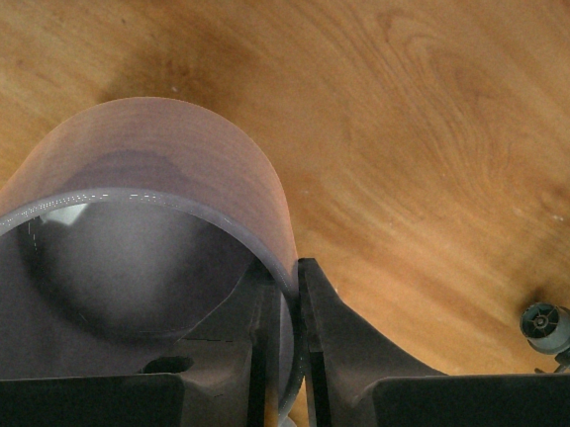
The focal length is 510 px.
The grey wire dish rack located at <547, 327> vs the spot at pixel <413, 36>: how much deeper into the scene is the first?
69 mm

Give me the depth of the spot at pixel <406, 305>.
341 mm

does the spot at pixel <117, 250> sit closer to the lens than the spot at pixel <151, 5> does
Yes

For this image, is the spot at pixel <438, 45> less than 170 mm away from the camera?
No

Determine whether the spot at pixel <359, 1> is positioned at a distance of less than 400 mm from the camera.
Yes

